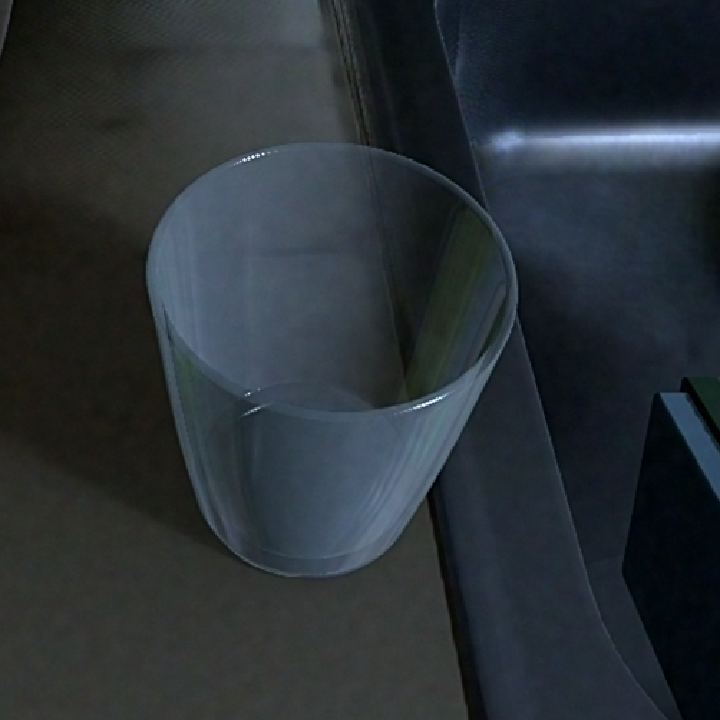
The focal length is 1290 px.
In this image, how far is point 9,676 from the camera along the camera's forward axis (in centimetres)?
31.2

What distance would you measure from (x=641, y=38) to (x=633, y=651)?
275 mm

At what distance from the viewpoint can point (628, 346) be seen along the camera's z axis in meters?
0.553

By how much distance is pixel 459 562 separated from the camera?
13.40 inches

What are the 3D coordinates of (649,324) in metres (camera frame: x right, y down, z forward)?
(0.121, -0.016, 0.562)

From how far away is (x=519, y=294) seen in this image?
22.22 inches

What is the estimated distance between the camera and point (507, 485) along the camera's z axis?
36.1 centimetres

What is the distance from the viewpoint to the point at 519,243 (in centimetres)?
58.3

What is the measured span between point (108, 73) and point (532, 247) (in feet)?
0.717

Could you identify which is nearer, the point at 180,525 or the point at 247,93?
the point at 180,525

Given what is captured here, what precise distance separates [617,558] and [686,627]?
37.8 centimetres

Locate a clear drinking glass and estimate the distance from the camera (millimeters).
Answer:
(359,281), 337 millimeters

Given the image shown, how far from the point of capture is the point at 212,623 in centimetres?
32.7

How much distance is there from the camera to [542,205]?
59.9 cm

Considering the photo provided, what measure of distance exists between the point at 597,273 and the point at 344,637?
0.290 metres

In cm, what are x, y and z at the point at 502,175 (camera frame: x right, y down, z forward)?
(6.6, -8.6, 60.7)
